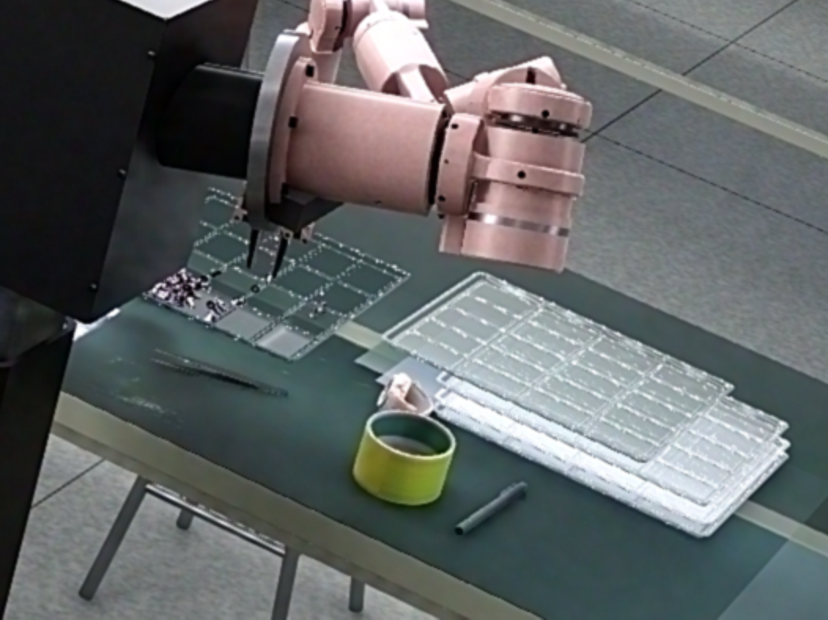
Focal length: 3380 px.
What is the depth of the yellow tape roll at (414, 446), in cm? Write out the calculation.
Actual size ≈ 8.4 cm
Edge pixels: (360, 444), (446, 470)
Apparent size = √((446 − 360)² + (470 − 444)²) = 90 px
Distance = focal length × actual size ÷ apparent size = 3380 × 8.4 ÷ 90 = 315.5 cm
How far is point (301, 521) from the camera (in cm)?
310.0
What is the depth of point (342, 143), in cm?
272.5
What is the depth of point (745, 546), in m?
3.257
